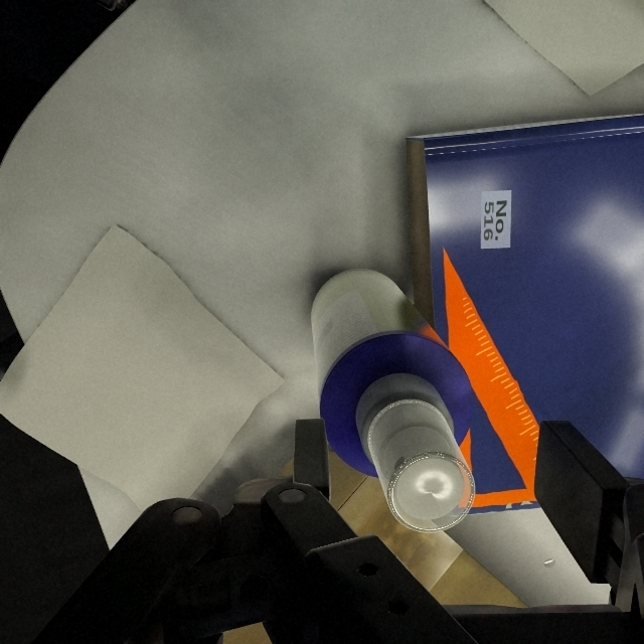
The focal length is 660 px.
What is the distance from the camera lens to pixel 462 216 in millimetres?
298

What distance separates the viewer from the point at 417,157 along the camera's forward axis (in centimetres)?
30.9

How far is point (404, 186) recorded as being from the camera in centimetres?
33.5

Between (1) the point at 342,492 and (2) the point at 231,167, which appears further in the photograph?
(2) the point at 231,167

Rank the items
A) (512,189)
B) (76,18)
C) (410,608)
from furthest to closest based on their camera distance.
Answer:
(76,18) > (512,189) > (410,608)

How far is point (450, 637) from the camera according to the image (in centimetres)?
7.9

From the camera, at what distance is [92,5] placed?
967 millimetres

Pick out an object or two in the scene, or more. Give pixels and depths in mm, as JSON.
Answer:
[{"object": "clear cylindrical cap", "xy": [428, 472], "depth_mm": 160}, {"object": "white tissue", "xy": [82, 362], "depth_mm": 348}, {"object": "bottle", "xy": [399, 346], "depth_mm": 210}]

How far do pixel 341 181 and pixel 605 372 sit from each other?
157 millimetres

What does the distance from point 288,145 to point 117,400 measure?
6.35 inches

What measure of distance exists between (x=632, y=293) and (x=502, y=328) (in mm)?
62

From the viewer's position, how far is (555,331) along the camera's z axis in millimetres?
310

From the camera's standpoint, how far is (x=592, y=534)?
135mm

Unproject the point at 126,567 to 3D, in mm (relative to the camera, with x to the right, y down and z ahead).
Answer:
(-29, 37, 99)

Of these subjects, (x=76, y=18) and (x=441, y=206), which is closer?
(x=441, y=206)

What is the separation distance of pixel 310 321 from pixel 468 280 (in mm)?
89

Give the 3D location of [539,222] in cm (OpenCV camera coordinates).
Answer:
(9.8, -4.5, 29.9)

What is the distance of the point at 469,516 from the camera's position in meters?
0.380
